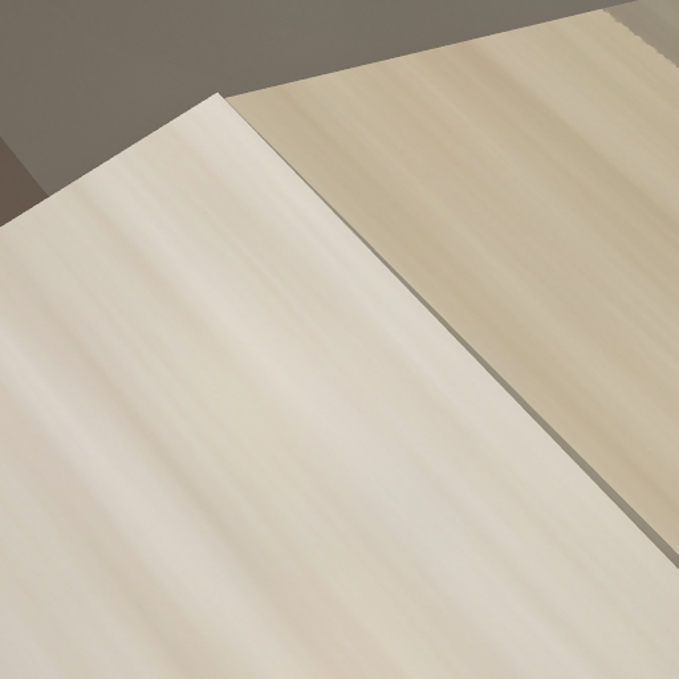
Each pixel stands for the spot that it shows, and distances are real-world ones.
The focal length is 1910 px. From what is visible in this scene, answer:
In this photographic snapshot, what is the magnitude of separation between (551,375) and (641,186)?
0.06 meters

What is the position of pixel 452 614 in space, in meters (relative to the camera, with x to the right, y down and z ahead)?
(0.023, 0.055, 0.380)

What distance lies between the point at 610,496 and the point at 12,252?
14.6cm

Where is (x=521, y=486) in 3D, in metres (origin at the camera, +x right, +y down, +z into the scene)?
(0.038, 0.031, 0.400)

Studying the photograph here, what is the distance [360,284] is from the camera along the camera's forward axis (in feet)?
1.42

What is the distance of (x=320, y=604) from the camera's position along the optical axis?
38.1 centimetres

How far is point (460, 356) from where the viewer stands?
421mm

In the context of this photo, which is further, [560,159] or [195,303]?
[560,159]

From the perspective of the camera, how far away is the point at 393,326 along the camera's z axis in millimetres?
425

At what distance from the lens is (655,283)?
43.3cm

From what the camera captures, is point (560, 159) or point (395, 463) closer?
point (395, 463)

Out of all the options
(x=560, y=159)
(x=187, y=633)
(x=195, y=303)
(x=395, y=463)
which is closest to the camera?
(x=187, y=633)

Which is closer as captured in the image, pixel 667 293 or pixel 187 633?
pixel 187 633

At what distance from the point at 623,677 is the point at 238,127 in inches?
6.61

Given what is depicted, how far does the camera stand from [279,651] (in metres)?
0.37

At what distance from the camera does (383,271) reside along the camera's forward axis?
435 millimetres

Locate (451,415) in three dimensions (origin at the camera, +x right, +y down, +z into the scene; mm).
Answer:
(24, 16, 410)

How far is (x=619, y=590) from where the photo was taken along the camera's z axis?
1.261 ft

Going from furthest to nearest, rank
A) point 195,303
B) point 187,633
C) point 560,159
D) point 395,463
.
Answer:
point 560,159, point 195,303, point 395,463, point 187,633

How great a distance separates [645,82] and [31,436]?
17.8 centimetres

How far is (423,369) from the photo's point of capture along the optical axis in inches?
16.46

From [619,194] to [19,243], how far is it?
0.14 metres

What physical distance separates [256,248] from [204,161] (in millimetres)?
30
